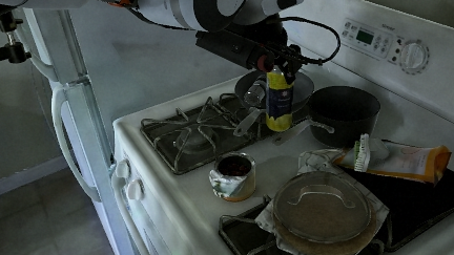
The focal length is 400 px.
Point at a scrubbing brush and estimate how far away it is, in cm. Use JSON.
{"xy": [360, 162], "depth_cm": 76.8}
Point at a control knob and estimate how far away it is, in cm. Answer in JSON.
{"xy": [412, 56], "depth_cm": 81.0}
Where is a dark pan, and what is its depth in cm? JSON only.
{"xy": [350, 113], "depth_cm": 101.6}
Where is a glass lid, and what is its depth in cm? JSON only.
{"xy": [304, 199], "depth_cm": 69.4}
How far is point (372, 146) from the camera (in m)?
0.787
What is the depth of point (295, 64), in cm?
71.6
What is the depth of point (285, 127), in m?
0.853
